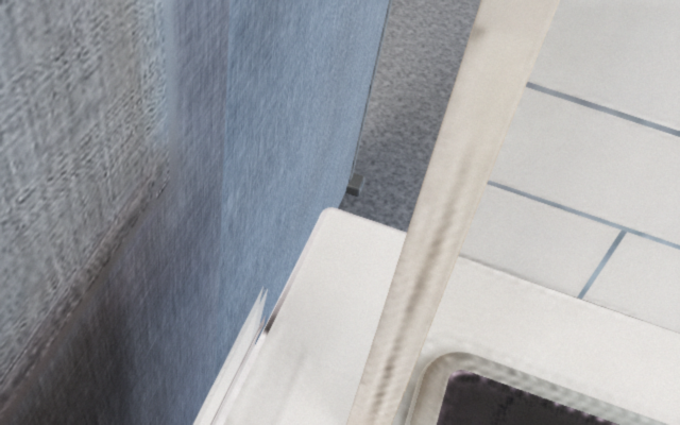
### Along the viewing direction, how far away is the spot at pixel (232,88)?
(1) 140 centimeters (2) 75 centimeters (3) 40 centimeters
(3)

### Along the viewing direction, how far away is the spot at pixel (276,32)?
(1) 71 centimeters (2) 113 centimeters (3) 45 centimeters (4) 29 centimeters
(3)

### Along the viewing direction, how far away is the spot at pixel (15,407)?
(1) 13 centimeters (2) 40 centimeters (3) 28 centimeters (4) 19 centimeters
(3)

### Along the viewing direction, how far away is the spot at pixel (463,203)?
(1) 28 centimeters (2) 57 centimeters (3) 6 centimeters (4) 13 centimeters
(4)

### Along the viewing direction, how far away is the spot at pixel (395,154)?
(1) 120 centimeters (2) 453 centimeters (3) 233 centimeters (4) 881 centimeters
(1)

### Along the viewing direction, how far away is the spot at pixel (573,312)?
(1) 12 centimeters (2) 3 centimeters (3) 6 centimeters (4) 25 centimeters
(4)

